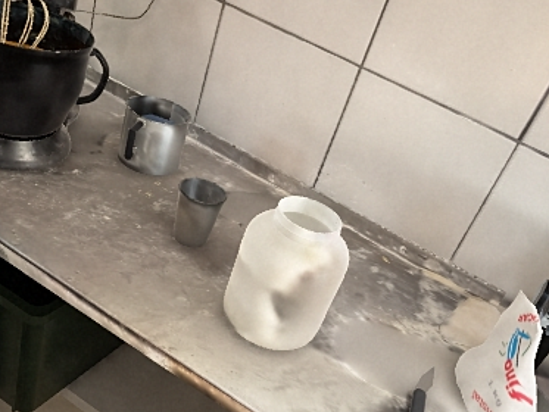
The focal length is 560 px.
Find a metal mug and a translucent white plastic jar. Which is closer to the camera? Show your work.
Metal mug: at (152, 144), depth: about 105.0 cm
Translucent white plastic jar: at (289, 275), depth: about 71.9 cm
Comparison: 71.9 < 105.0
Closer to the camera: translucent white plastic jar
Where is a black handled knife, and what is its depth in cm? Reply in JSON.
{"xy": [421, 395], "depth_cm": 80.4}
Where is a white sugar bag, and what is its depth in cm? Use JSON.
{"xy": [504, 389], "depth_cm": 76.1}
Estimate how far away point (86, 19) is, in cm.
131.0
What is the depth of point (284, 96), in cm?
116.2
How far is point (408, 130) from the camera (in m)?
1.076
